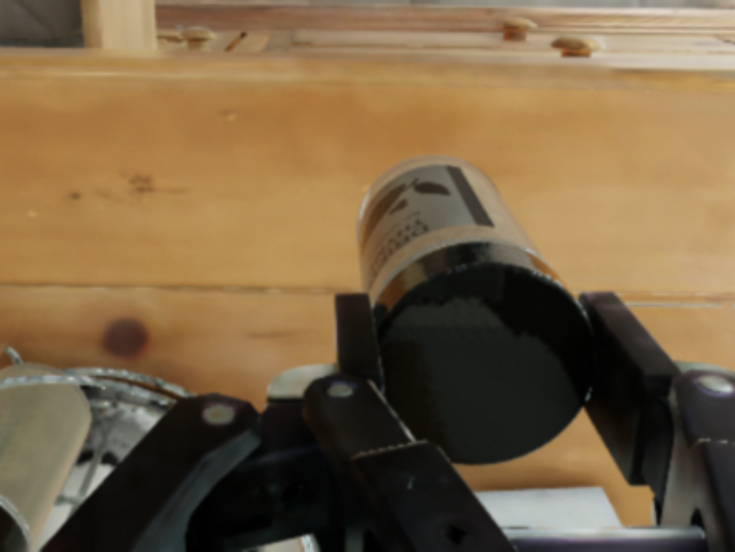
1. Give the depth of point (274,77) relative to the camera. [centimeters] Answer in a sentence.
From the viewpoint of this photo, point (274,77) is 28.7 cm away.
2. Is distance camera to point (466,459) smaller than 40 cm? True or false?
true
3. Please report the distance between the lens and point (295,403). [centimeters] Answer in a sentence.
The range from the camera to point (295,403) is 13.0 cm.
